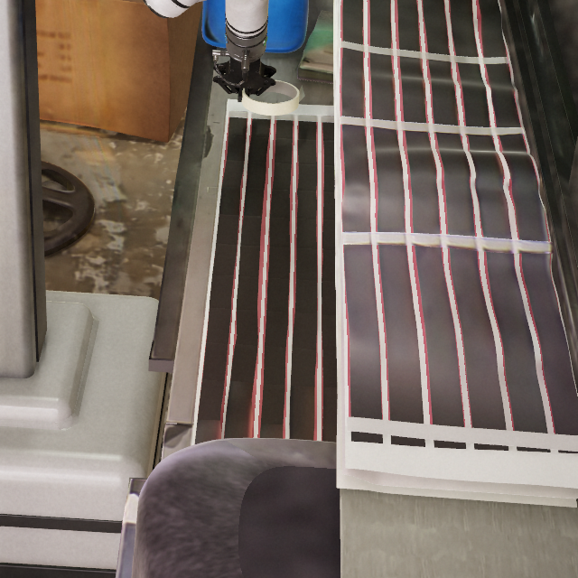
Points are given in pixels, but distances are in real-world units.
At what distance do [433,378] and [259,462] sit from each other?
0.558 feet

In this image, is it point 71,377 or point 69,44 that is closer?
point 71,377

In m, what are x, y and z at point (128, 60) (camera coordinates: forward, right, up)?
(3.798, -0.384, 0.546)

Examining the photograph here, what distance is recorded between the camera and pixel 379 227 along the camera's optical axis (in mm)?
1581

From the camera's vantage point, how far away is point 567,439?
133.0 cm

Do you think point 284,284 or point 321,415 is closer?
point 321,415

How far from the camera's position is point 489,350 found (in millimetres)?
1425

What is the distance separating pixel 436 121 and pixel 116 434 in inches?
38.46

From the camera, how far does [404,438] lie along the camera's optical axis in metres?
1.319

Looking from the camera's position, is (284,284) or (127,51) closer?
(284,284)

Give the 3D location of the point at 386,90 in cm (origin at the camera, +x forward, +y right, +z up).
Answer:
(182.4, 11.3, 22.8)

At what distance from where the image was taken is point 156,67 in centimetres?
379.3

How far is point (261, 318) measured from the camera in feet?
6.451

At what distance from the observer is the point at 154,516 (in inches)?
51.37

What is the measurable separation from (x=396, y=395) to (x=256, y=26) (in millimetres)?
877

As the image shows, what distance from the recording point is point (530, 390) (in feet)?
4.522

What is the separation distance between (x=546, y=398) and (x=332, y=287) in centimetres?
68.1
